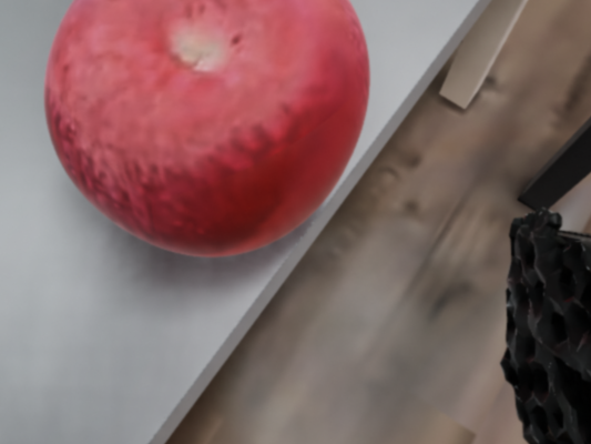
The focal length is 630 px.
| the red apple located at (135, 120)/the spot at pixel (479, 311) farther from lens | the spot at pixel (479, 311) |
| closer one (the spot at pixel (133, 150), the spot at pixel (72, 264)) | the spot at pixel (133, 150) |
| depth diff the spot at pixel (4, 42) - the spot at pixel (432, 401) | -679 millimeters |
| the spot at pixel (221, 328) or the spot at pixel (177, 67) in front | the spot at pixel (177, 67) |
